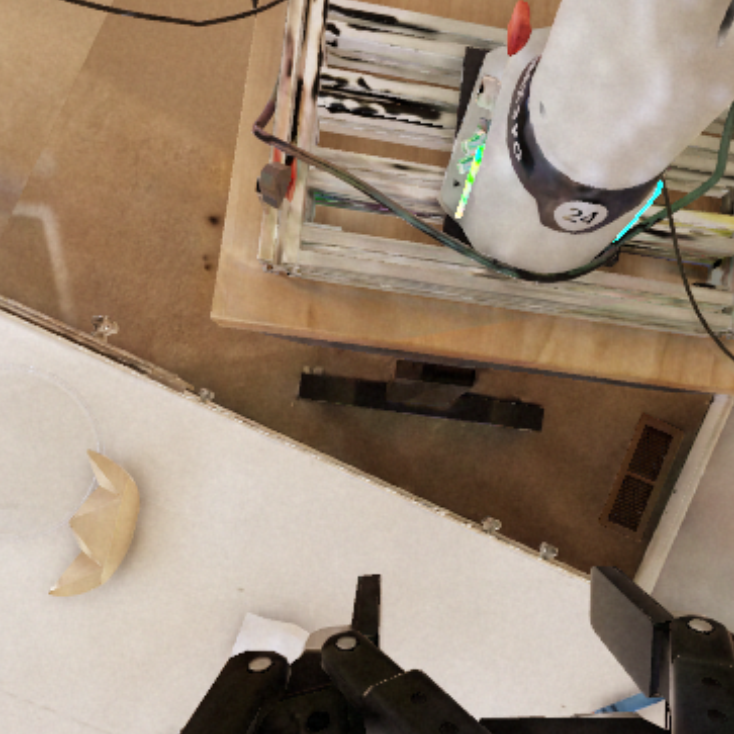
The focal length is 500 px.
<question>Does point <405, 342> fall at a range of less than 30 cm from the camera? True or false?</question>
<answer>False</answer>
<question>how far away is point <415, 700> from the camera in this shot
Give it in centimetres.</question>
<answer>7.5 cm</answer>
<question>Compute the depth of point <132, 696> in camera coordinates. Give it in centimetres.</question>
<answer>24.9 cm</answer>
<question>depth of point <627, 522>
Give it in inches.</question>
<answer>50.5 in</answer>
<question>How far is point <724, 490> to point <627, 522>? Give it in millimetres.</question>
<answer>253 mm</answer>
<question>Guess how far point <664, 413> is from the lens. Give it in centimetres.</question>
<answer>135.1 cm</answer>
